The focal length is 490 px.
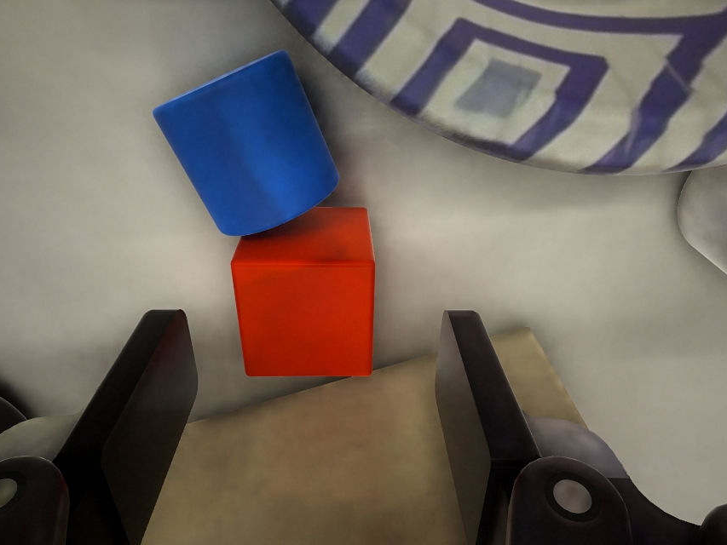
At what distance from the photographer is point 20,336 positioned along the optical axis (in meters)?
0.137

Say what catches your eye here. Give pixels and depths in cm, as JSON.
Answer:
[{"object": "red cube", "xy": [313, 309], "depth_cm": 10.1}, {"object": "blue block", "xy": [248, 165], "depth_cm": 8.8}]

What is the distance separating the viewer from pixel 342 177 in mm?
120

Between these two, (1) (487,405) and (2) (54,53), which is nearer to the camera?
(1) (487,405)

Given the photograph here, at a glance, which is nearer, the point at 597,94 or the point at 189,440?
the point at 597,94

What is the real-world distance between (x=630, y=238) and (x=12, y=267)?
16.3cm

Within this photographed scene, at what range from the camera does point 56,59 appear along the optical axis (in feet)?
0.340

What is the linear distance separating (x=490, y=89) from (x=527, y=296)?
78 millimetres

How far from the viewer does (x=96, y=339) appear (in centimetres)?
13.9

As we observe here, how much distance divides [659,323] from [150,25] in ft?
0.501

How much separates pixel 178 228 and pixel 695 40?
0.377 feet

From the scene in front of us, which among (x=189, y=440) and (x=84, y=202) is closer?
(x=84, y=202)

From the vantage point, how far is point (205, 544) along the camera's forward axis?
0.115 m

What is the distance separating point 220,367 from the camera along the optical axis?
14.6cm

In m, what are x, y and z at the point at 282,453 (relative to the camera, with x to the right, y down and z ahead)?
(-0.022, 0.049, 0.132)

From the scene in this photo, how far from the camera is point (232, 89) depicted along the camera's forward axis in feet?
0.269

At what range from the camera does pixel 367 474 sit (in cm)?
11.7

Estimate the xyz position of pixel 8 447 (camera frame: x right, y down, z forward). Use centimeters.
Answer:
(-4.9, 2.4, 6.6)
